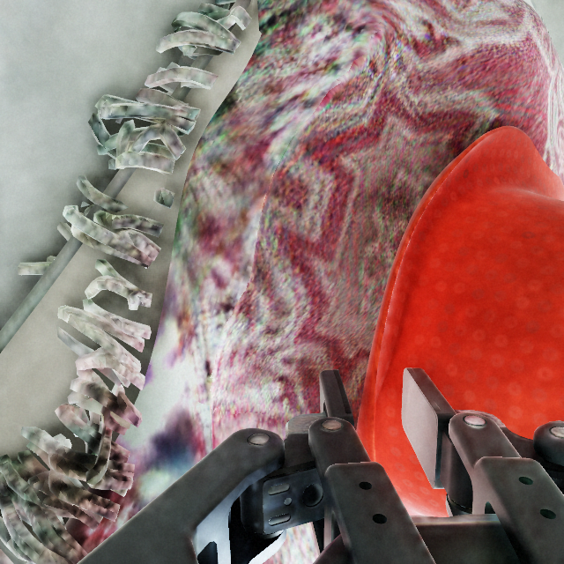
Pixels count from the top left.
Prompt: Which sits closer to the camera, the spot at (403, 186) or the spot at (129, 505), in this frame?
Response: the spot at (129, 505)

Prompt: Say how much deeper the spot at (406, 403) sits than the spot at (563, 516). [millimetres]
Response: about 81 mm

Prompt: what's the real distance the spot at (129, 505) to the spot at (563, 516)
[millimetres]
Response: about 145 mm

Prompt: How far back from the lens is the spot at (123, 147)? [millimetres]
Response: about 188 mm

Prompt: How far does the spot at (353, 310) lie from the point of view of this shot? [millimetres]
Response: about 200 mm

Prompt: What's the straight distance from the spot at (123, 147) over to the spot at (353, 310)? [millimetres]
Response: about 114 mm

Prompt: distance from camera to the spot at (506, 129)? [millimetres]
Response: about 208 mm

